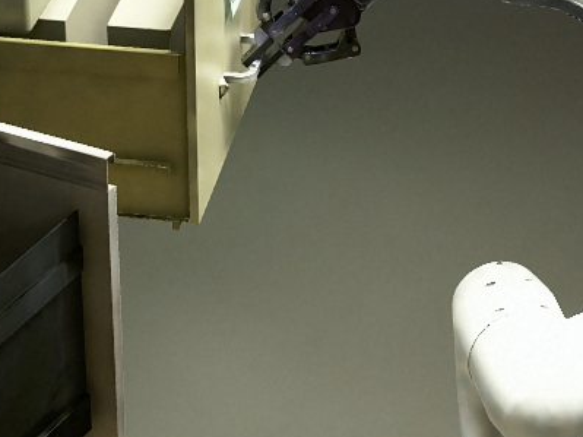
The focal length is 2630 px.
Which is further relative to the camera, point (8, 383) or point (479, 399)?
point (479, 399)

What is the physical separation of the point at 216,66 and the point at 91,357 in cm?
35.6

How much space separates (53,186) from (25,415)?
199 mm

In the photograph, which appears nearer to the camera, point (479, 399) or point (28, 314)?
point (28, 314)

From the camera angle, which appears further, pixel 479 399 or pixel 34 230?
pixel 479 399

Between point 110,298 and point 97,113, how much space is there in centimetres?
26.0

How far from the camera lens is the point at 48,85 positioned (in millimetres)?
2481

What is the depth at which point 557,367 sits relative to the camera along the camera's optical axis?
98.56 inches

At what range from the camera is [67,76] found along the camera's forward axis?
2.472 m

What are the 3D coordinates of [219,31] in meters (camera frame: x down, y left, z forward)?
(-0.181, 0.069, 2.540)

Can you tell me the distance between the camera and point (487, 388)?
2538mm

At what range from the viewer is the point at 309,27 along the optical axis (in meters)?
2.588

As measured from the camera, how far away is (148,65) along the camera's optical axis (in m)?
2.449

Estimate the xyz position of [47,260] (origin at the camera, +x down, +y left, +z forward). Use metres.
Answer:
(0.036, 0.207, 2.234)

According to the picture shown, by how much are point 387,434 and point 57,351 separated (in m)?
2.252

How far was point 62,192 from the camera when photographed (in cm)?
226.0

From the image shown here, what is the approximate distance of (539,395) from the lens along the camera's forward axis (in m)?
2.490

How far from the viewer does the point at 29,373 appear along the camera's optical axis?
225.4 cm

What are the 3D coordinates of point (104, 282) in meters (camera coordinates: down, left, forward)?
(0.056, 0.162, 2.285)

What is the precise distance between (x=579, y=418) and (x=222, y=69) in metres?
0.484

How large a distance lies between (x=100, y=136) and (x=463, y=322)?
0.417 m
